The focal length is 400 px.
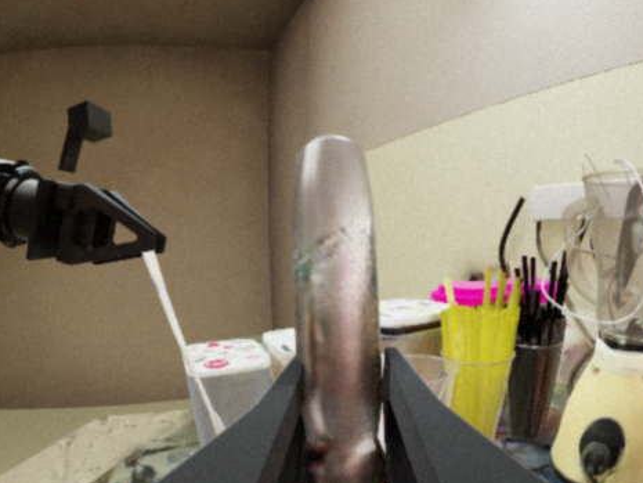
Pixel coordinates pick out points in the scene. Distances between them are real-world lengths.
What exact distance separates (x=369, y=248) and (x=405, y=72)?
4.591ft

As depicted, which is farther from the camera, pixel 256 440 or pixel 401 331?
pixel 401 331

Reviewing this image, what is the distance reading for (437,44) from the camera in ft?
3.772

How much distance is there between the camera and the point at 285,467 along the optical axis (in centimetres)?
9.0

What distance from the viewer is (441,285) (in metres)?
0.588

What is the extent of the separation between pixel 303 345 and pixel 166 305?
241 mm

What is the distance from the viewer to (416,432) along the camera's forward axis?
0.062m

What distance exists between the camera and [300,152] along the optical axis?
0.121 meters

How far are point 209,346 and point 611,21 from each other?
0.974m

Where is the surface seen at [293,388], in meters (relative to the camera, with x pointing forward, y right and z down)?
(0.086, -0.007, 0.033)

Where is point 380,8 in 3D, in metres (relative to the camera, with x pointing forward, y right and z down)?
(1.462, 0.234, -0.984)

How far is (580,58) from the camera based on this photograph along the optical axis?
0.681 meters

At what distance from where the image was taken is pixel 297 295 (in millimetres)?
107

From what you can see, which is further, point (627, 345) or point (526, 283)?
point (526, 283)

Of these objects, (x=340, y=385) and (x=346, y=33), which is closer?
(x=340, y=385)

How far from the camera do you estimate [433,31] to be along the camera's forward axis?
1162mm
